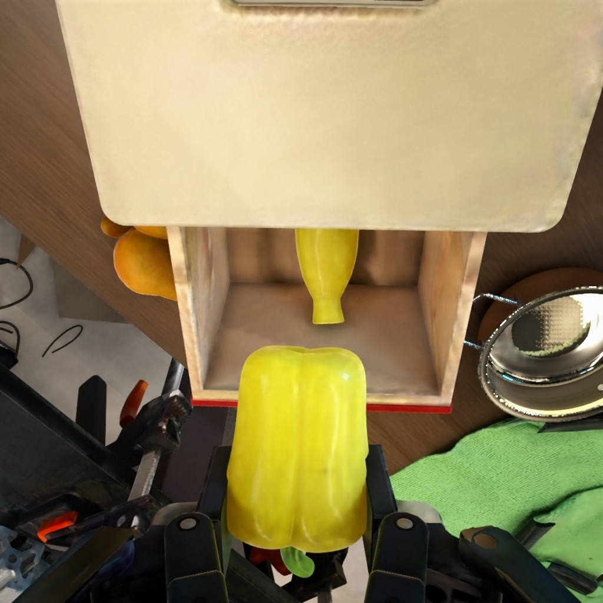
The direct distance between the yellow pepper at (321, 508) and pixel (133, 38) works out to 14 cm.
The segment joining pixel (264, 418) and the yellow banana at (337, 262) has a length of 13 cm.
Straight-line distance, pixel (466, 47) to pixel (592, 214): 19 cm.
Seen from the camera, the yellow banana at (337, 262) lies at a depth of 27 cm.
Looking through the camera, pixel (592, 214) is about 30 cm away.
